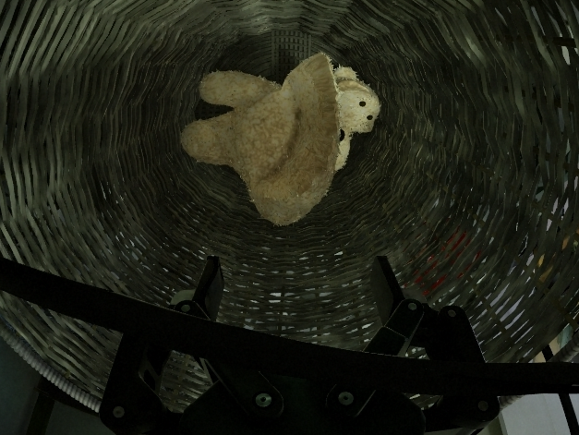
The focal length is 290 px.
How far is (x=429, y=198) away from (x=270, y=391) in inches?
6.66

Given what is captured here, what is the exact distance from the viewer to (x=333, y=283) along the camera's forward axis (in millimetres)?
231

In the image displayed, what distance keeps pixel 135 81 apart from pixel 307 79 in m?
0.122

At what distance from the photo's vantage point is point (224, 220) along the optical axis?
280 mm

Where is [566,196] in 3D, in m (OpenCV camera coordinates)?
(0.114, -0.009, 0.082)

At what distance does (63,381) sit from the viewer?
0.357ft

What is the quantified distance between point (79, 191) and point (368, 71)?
0.245m

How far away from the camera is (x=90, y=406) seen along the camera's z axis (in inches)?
4.59

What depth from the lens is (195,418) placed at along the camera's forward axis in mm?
76

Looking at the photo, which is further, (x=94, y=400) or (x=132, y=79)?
(x=132, y=79)

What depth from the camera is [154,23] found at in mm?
128

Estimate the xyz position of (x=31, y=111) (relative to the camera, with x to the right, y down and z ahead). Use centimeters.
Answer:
(-11.1, -4.6, 8.6)

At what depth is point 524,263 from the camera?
10.9cm

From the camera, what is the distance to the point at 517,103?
89 mm

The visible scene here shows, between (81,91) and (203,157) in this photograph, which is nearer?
(81,91)

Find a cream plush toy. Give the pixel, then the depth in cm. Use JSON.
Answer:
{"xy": [269, 149], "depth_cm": 23.9}

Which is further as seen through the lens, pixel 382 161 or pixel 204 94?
pixel 382 161

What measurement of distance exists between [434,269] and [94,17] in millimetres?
230
